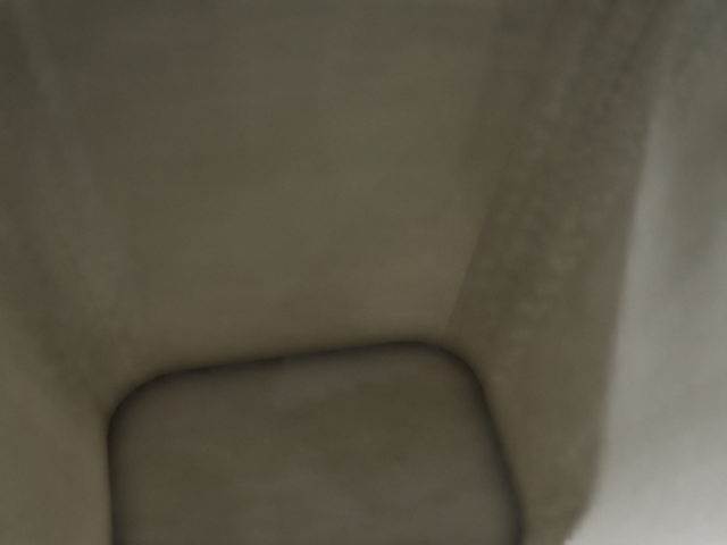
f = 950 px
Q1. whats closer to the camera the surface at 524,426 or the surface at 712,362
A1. Weighing the surface at 524,426 against the surface at 712,362 for camera distance, the nearer is the surface at 712,362.

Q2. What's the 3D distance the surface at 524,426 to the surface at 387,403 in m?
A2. A string stretched from the surface at 524,426 to the surface at 387,403 would measure 0.052 m.

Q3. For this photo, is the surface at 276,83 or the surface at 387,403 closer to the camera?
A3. Of the surface at 276,83 and the surface at 387,403, the one in front from the camera's view is the surface at 276,83.

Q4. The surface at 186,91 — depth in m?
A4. Along the camera's viewing axis, the surface at 186,91 is 0.224 m out.

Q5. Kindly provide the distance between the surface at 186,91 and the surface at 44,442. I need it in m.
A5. The 3D distance between the surface at 186,91 and the surface at 44,442 comes to 0.098 m.

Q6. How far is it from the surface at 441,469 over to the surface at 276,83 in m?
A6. Measured point to point, the surface at 441,469 and the surface at 276,83 are 0.150 m apart.

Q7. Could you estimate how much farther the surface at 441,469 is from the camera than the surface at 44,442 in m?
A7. Relative to the camera, the surface at 441,469 is deeper than the surface at 44,442 by 0.071 m.

